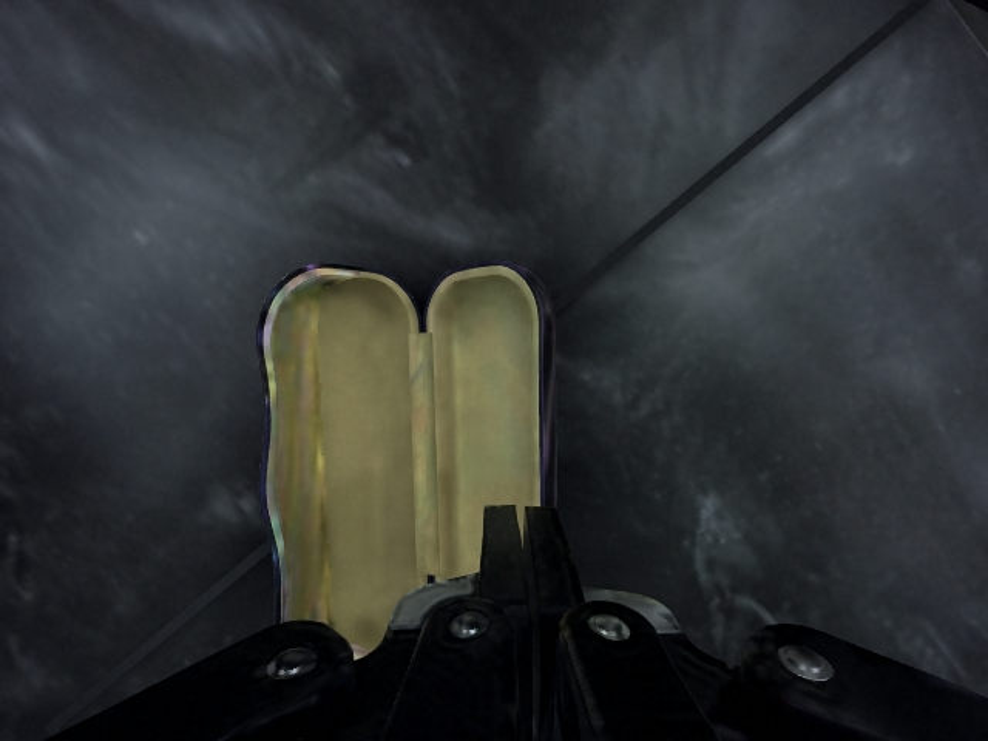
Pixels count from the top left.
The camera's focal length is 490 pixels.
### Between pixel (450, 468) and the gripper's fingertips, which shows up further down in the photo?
The gripper's fingertips are further down in the photo.

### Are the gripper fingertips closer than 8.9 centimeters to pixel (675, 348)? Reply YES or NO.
NO

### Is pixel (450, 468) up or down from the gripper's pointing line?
For pointing at pixel (450, 468), the required vertical shift in the gripper frame is down.

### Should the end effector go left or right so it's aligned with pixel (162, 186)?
Going by the photo, left.

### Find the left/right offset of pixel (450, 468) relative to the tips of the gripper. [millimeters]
24 millimeters to the left to line up with pixel (450, 468).

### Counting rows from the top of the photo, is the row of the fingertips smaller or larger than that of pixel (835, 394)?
The row number is larger for the fingertips.

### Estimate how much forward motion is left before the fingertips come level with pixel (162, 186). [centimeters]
Pixel (162, 186): 11.5 centimeters.

